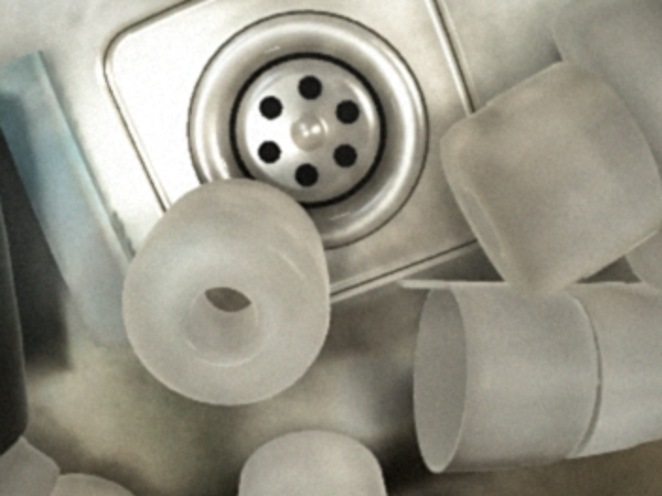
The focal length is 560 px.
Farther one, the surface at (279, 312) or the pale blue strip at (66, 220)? the pale blue strip at (66, 220)
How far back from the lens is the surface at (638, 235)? 12 centimeters
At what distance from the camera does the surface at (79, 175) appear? 15 centimeters
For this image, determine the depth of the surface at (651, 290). 15 centimeters
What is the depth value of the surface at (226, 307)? 17 centimeters
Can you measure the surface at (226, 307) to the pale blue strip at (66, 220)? 6 centimeters
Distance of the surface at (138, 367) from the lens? 18 centimeters
